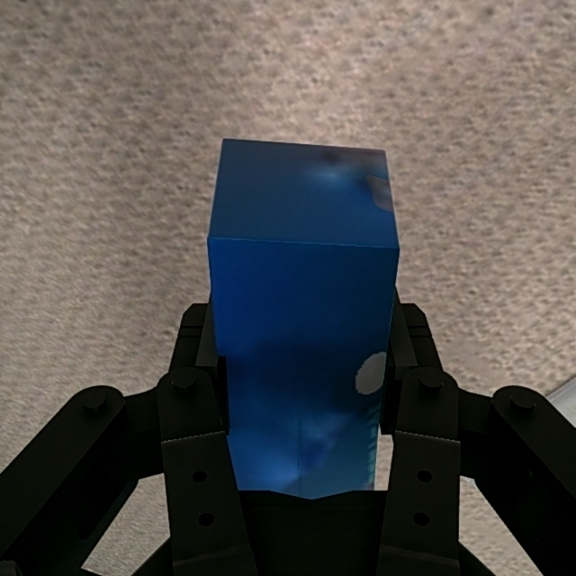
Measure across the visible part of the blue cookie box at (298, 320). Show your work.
Physical size ≈ 4.0 cm
Edge pixels: (213, 314), (390, 327)
Size in the image = √((390 − 213)² + (327 − 314)²) = 177 px
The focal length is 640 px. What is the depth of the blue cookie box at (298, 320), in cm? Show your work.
Depth = focal length × physical size / size in the image = 640 × 4.0 / 177 = 14.5 cm
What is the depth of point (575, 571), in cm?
11.7
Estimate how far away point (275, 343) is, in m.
0.146
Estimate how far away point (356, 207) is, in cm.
14.6
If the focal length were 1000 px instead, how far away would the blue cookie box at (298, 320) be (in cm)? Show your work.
Depth = focal length × physical size / size in the image = 1000 × 4.0 / 177 = 22.6 cm
